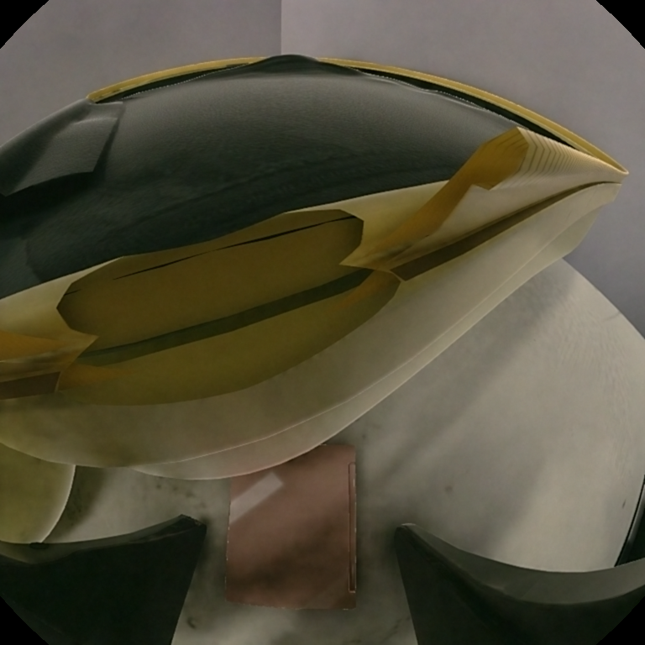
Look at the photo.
proximity winner the flat pink box at pixel [307, 529] vs the yellow luggage at pixel [246, 280]:
the yellow luggage
proximity winner the point at [406, 125] vs the point at [343, 64]:
the point at [406, 125]
proximity winner the point at [343, 23] vs the point at [219, 440]:
the point at [219, 440]
viewer distance to the point at [558, 453]:
4.7 inches
est. distance the flat pink box at pixel [307, 529] to the point at [343, 64]:
20.3 inches
the point at [458, 530] z distance from camera:
4.0 inches
the point at [417, 439] depth:
5.1 inches
